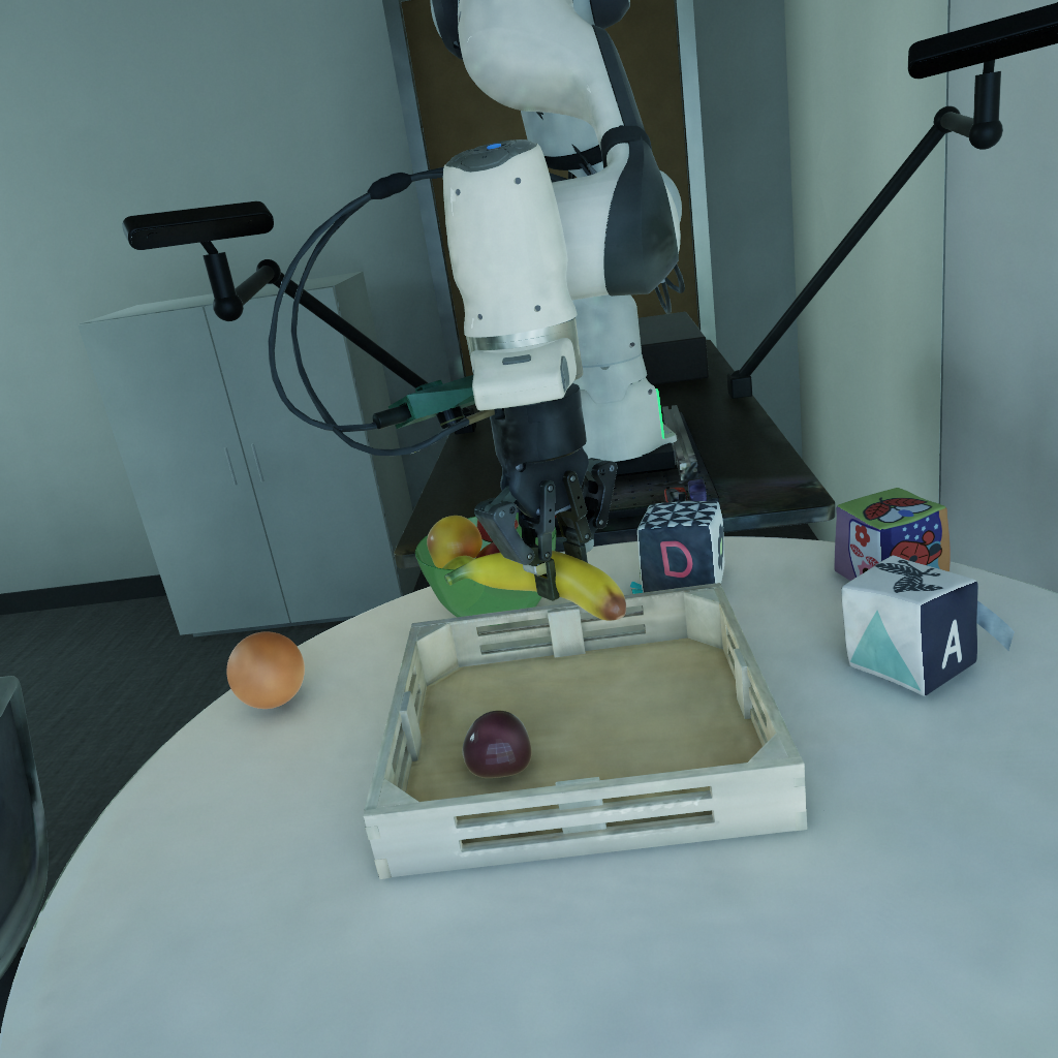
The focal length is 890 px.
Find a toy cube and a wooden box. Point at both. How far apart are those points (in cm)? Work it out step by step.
Toy cube: pixel (914, 634), depth: about 71.2 cm
Wooden box: pixel (611, 741), depth: about 72.8 cm
Offset in the image plane: about 25.7 cm
Depth offset = 72.8 - 71.2 = 1.6 cm
Distance = sqrt(offset in the image plane^2 + depth offset^2) = sqrt(25.7^2 + 1.6^2) = 25.7 cm
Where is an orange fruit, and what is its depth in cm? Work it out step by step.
Pixel: (258, 662)
Edge pixels: (227, 670), (304, 670)
Span in the image = 304 - 227 = 77 px
Actual span: about 7.1 cm
Distance from the camera = focal length * actual span / span in the image = 890 * 7.1 / 77 = 82.1 cm
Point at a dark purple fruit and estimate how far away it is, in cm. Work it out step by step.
Pixel: (504, 745)
Edge pixels: (462, 744), (530, 744)
Span in the image = 530 - 462 = 68 px
Actual span: about 5.3 cm
Distance from the camera = focal length * actual span / span in the image = 890 * 5.3 / 68 = 69.4 cm
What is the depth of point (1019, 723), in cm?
68.3
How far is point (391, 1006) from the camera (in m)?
0.53
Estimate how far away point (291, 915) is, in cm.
60.8
